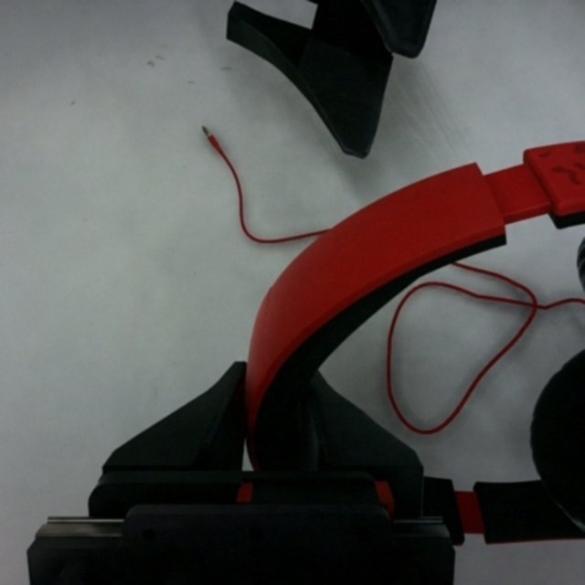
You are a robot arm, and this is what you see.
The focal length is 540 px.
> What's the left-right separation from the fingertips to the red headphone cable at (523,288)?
From here, 15.8 centimeters right.
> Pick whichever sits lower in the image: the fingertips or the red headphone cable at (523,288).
The fingertips are lower in the image.
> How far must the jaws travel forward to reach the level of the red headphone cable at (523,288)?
16.4 centimeters more.
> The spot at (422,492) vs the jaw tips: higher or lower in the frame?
The spot at (422,492) is lower in the frame.
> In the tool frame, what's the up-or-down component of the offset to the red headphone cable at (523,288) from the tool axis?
1.3 centimeters up relative to the gripper axis.
